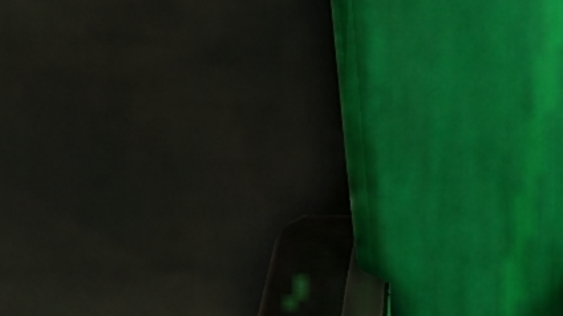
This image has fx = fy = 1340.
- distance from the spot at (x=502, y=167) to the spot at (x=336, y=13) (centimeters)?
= 1.0
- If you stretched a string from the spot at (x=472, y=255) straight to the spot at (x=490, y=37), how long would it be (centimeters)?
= 1.0
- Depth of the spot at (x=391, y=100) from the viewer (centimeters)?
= 6.0
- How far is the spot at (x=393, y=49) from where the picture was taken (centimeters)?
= 5.9
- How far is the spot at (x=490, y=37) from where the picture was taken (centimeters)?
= 5.9
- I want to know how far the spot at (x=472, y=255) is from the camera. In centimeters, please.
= 6.2
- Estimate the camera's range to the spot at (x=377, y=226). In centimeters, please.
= 6.3
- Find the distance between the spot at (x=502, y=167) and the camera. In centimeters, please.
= 6.1
